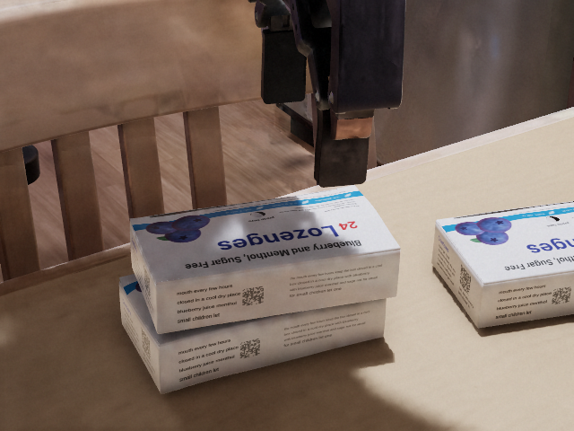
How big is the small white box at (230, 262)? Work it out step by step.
Physical span ≈ 12.6 cm
Edge pixels: (136, 277), (394, 238)
Span in pixels = √((394 − 136)² + (277 − 238)²) = 261 px
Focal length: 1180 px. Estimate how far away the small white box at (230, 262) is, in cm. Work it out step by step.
Distance = focal length × physical span / span in pixels = 1180 × 12.6 / 261 = 57.0 cm
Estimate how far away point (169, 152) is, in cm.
251.9
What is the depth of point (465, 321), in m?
0.621
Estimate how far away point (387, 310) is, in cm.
62.8
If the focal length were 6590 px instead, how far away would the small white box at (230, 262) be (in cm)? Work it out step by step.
Distance = focal length × physical span / span in pixels = 6590 × 12.6 / 261 = 318.1 cm
